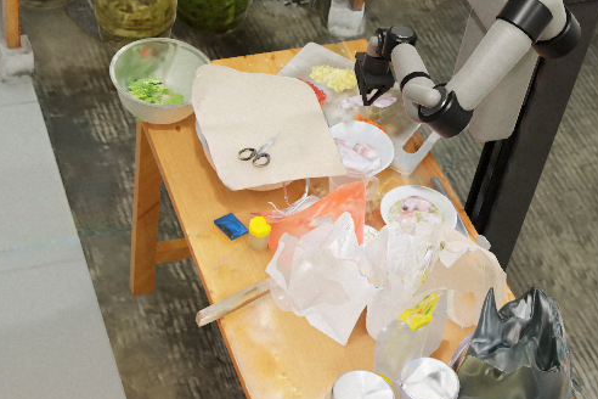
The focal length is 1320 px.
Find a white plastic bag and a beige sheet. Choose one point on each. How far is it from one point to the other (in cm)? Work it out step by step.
White plastic bag: pixel (312, 273), depth ≈ 255.1 cm
Beige sheet: pixel (299, 151), depth ≈ 276.6 cm
Difference in the image plane ≈ 24.6 cm
Depth difference = 276.6 - 255.1 = 21.5 cm
Straight-line distance = sqrt(difference in the image plane^2 + depth difference^2) = sqrt(24.6^2 + 21.5^2) = 32.7 cm
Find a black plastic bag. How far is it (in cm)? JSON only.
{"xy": [495, 372], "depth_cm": 235.4}
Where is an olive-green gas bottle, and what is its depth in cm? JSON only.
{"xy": [125, 1], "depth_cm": 409.0}
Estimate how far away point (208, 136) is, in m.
2.751
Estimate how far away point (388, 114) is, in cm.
301.2
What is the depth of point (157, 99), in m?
2.942
